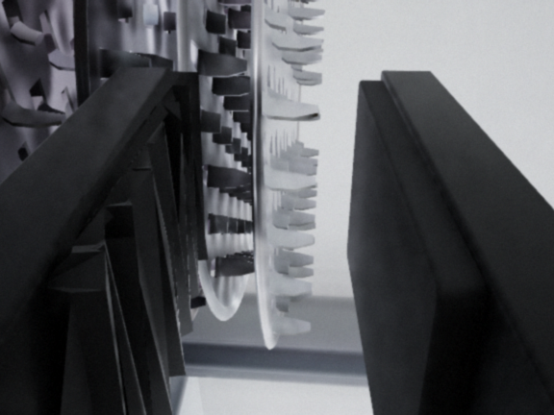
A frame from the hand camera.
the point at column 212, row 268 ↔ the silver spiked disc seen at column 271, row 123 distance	0.068m
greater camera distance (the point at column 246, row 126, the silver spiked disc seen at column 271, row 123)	the point at column 246, row 126
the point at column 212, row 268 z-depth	0.147m
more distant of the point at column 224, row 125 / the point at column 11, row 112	the point at column 224, row 125
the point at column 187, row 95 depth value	0.069m
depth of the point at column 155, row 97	0.065m
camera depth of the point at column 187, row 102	0.070m
